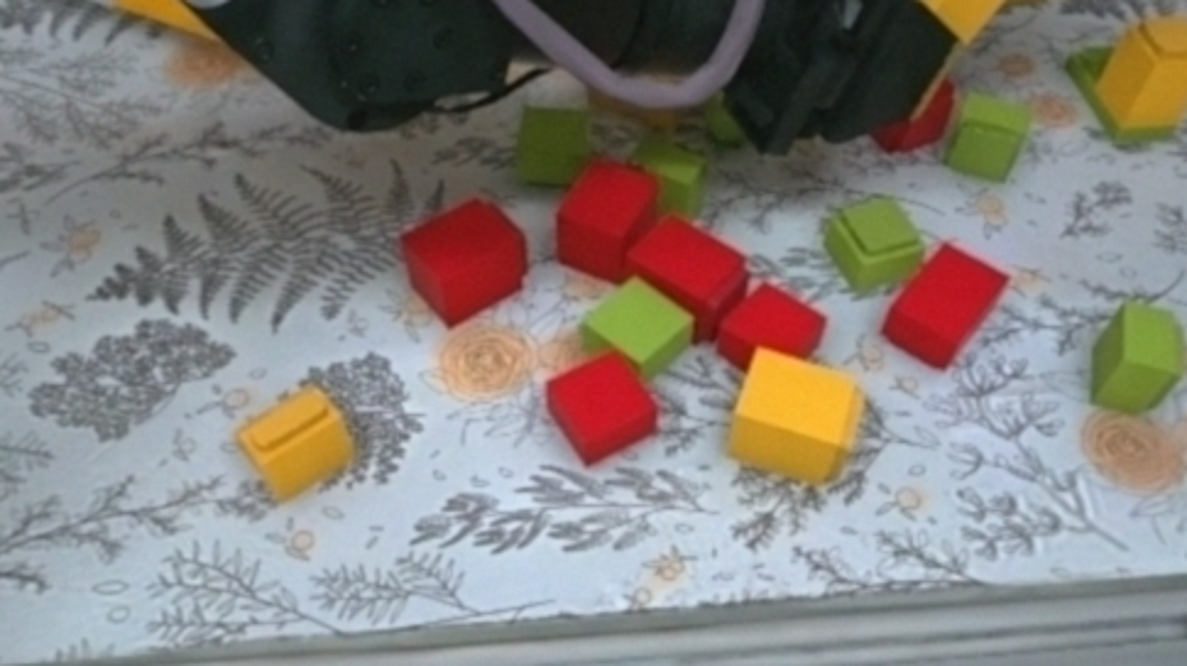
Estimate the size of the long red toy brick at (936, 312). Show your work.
Real size: about 5.2 cm
Edge pixels: (905, 354), (978, 258)
Size in pixels = sqrt((978 - 905)^2 + (354 - 258)^2) = 121 px
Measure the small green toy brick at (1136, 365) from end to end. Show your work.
Real size: about 4.4 cm
Edge pixels: (1125, 413), (1150, 306)
Size in pixels = sqrt((1150 - 1125)^2 + (413 - 306)^2) = 110 px
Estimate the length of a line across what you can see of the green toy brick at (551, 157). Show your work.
Real size: about 3.7 cm
Edge pixels: (550, 185), (555, 107)
Size in pixels = sqrt((555 - 550)^2 + (185 - 107)^2) = 78 px
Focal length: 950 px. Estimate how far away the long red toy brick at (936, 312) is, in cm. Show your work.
Distance from the camera = focal length * real size / size in pixels = 950 * 5.2 / 121 = 40.8 cm
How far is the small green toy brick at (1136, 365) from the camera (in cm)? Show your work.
Distance from the camera = focal length * real size / size in pixels = 950 * 4.4 / 110 = 38.0 cm
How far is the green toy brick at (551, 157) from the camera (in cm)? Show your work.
Distance from the camera = focal length * real size / size in pixels = 950 * 3.7 / 78 = 45.1 cm
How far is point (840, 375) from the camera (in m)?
0.354
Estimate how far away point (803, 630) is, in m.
0.331
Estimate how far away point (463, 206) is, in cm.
39.9
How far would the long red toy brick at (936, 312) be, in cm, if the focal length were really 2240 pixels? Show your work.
Distance from the camera = focal length * real size / size in pixels = 2240 * 5.2 / 121 = 96.3 cm
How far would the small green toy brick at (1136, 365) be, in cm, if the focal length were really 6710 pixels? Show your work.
Distance from the camera = focal length * real size / size in pixels = 6710 * 4.4 / 110 = 268.4 cm
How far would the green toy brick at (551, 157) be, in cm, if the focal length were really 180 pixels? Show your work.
Distance from the camera = focal length * real size / size in pixels = 180 * 3.7 / 78 = 8.5 cm
